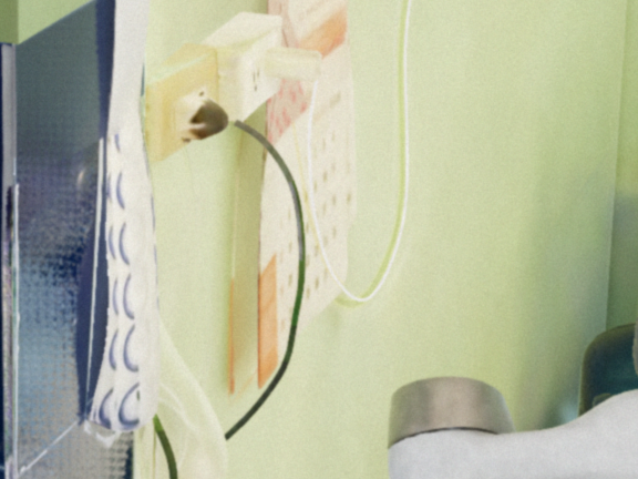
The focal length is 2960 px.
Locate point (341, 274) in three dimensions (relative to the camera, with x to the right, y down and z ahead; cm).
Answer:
(2.4, 3.7, 312.3)

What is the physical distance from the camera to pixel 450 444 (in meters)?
2.275

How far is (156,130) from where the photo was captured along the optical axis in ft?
8.287

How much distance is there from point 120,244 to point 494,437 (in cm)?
32.3

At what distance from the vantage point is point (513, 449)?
2.267 meters

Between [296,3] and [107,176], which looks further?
[296,3]

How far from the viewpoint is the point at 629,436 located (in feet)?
7.413

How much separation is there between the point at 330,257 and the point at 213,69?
518 millimetres

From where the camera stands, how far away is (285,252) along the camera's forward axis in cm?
288.5

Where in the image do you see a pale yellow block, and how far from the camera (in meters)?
(178, 109), 2.536 meters

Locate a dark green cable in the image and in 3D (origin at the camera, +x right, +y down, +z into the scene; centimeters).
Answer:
(172, 476), at (-12.1, 19.5, 244.5)

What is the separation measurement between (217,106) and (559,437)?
0.467 meters

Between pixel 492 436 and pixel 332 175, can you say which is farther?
pixel 332 175

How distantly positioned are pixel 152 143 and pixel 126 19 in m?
0.317

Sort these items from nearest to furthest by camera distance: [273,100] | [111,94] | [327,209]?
[111,94], [273,100], [327,209]

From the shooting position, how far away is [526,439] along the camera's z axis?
2.270 m

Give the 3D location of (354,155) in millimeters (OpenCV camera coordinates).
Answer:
(38, -89, 3153)

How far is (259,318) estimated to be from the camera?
2791 mm

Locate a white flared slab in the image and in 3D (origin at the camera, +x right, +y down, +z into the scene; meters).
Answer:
(134, 342), at (-0.144, 0.080, 2.304)

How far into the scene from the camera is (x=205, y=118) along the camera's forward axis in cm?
253.1
